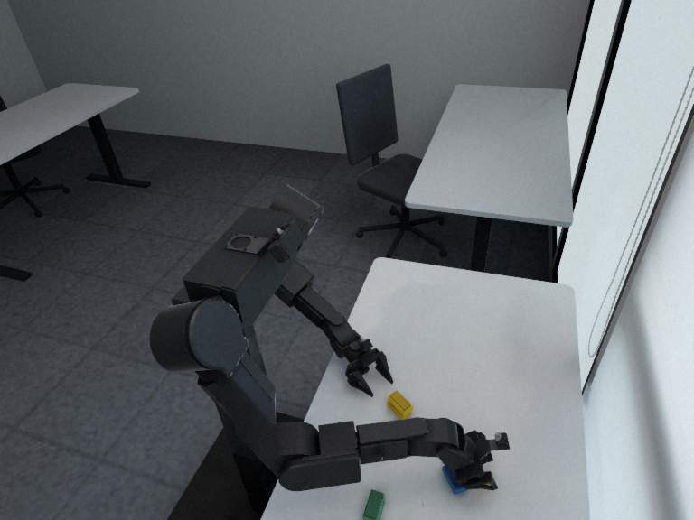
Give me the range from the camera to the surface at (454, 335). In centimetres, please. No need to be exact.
151 cm from the camera.
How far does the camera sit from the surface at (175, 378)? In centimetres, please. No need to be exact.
The camera is 238 cm from the surface at (175, 378).
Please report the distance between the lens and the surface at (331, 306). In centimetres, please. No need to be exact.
That's 141 cm.
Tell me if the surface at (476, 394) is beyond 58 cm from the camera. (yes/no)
yes
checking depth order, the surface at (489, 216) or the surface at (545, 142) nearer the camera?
The surface at (489, 216) sits closer.
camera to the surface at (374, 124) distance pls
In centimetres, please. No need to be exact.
290 cm.
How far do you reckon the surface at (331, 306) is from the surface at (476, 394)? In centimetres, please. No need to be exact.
Around 47 cm.
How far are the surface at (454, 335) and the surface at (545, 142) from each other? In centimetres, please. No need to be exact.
It comes to 152 cm.
